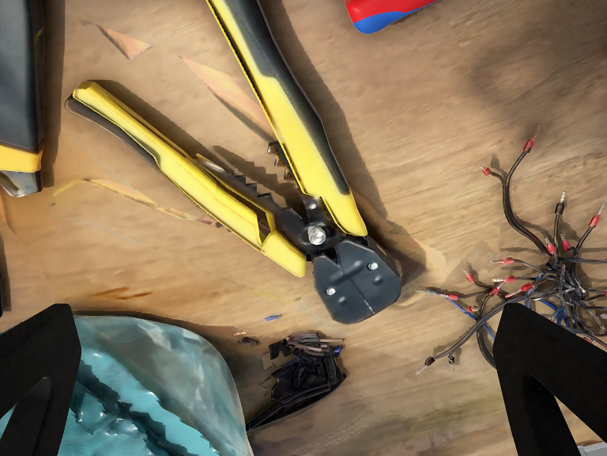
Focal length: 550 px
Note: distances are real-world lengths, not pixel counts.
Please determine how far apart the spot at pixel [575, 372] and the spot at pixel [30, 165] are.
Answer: About 269 mm
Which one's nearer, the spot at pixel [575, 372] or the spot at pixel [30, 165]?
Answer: The spot at pixel [575, 372]
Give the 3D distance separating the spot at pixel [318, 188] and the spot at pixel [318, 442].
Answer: About 247 mm
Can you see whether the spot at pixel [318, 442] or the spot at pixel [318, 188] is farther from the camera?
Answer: The spot at pixel [318, 442]
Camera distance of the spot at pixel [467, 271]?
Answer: About 350 mm
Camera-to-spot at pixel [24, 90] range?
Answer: About 253 mm
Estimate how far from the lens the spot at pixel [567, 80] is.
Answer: About 282 mm
